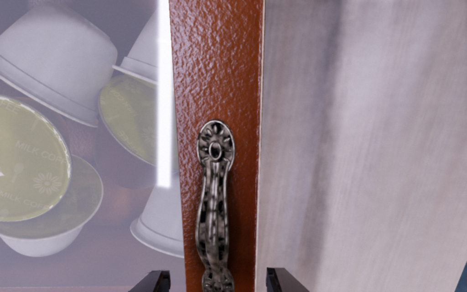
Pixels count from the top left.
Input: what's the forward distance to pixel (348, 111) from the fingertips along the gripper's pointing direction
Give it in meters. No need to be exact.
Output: 0.11 m
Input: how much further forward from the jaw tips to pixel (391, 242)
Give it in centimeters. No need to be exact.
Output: 10 cm
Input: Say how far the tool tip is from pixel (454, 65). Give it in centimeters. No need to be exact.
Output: 16 cm
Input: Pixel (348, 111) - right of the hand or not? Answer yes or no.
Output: yes
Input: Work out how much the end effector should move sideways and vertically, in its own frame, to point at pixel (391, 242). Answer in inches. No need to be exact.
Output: right by 4 in / down by 3 in
